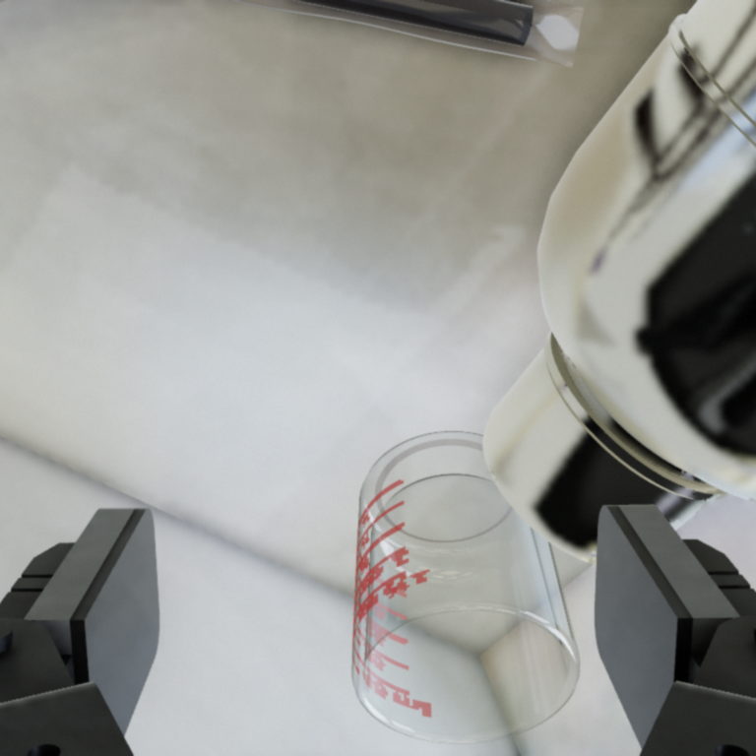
Q: Need the left-right offset of point column 294, row 532 wrt the fingertips.
A: 0.02 m left
Q: Determine the lateral and vertical displacement of the end effector required to align it with the clear measuring glass in the gripper's frame.
A: 0.02 m right; 0.05 m down
Q: How far away along the pointing direction is the clear measuring glass from the gripper fingertips?
A: about 0.09 m
Q: How far in the gripper's pointing direction does point column 294, row 532 lie beyond the fingertips?
A: about 0.11 m
